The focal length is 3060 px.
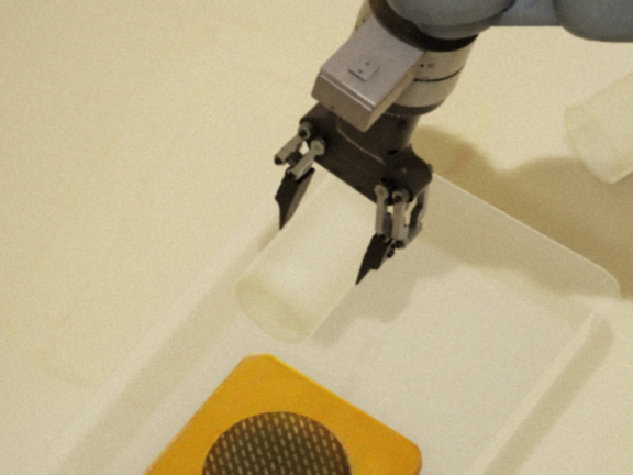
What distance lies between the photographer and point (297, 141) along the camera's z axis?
2019 mm

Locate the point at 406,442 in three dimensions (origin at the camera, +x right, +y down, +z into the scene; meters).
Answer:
(0.060, 0.136, 2.037)

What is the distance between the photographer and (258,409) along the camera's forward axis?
2055 millimetres

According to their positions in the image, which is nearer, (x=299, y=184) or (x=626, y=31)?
(x=626, y=31)

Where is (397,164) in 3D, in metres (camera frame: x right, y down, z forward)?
(0.053, -0.048, 1.991)

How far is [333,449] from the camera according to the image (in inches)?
80.23

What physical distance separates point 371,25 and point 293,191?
203 mm

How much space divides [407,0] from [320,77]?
0.233ft

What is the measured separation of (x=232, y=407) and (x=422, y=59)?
0.301 meters

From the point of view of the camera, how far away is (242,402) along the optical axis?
2.058 metres

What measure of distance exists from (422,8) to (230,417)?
35.0cm

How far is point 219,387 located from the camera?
2065mm

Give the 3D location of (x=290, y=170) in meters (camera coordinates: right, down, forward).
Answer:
(-0.017, -0.044, 2.049)

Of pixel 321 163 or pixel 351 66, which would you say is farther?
pixel 321 163

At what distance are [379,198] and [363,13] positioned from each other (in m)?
0.148

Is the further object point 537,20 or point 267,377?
point 267,377

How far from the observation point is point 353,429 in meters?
2.044

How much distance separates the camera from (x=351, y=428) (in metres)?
2.044

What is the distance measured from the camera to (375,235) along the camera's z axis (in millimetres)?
2043

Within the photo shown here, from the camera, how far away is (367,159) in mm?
2001
